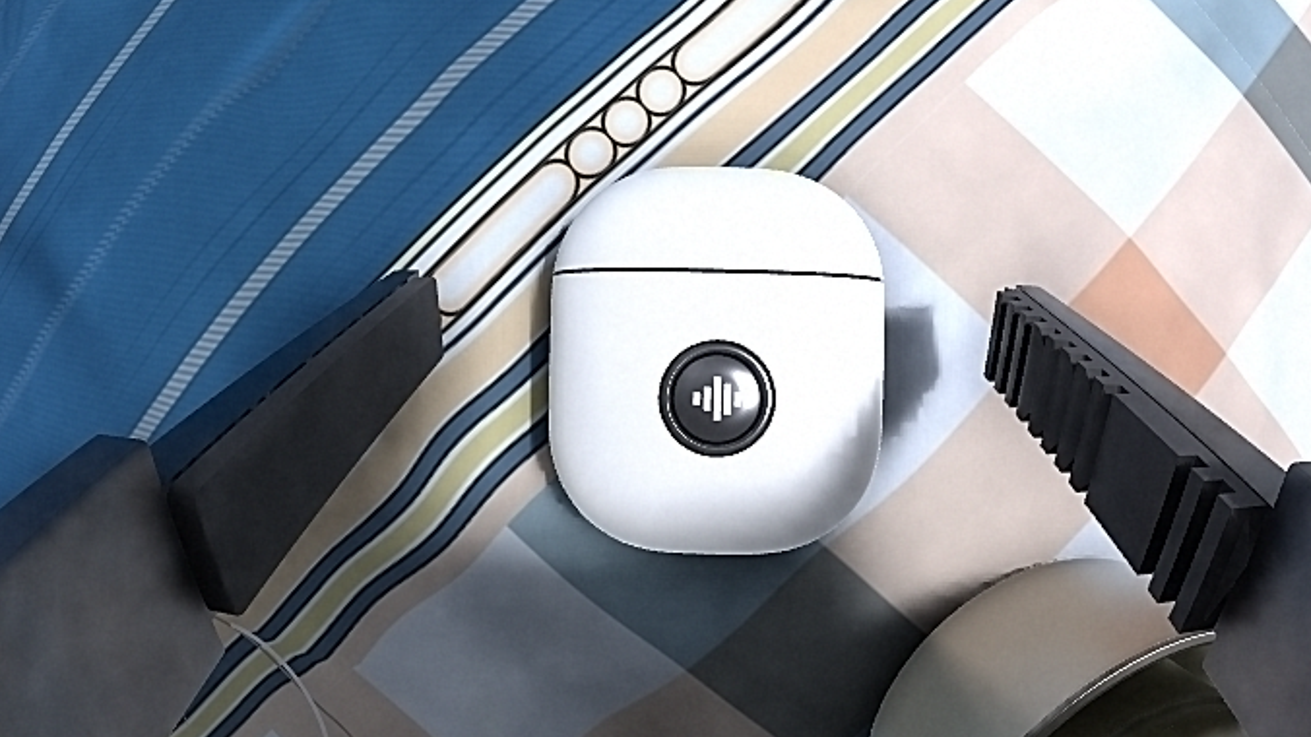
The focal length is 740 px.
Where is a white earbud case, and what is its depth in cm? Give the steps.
Pixel: (689, 425)
Endpoints: (716, 166), (716, 554)
Size in pixels = 554 - 166 = 388 px
True size: about 5.3 cm
Distance = focal length * true size / size in pixels = 740 * 5.3 / 388 = 10.1 cm
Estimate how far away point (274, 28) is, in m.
0.117
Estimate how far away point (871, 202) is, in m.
0.116
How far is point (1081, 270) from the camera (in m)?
0.116
